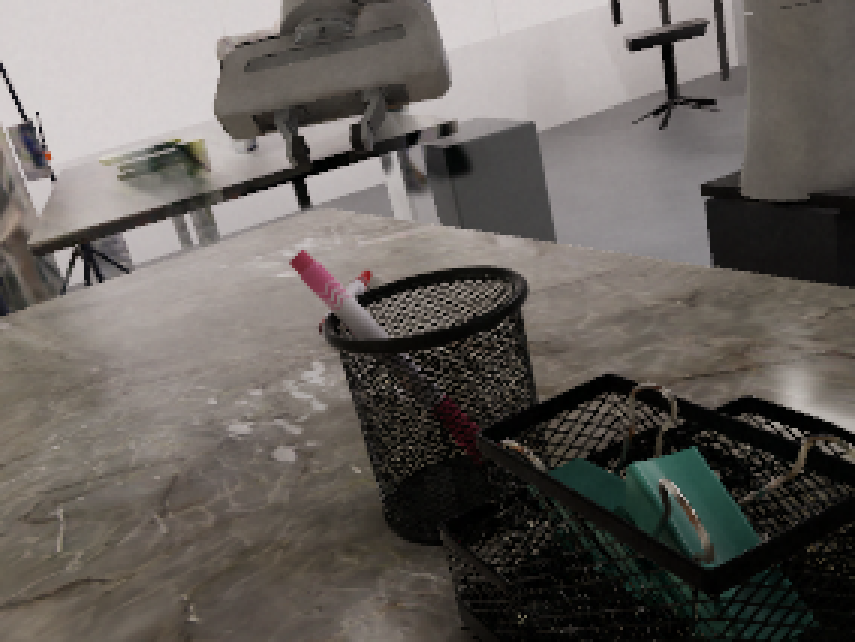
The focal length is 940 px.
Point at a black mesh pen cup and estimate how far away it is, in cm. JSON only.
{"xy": [404, 525], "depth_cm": 42.8}
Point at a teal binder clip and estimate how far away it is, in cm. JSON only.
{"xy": [594, 483], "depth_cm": 27.5}
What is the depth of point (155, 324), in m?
0.893
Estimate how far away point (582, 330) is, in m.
0.604
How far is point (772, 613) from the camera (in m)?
0.199
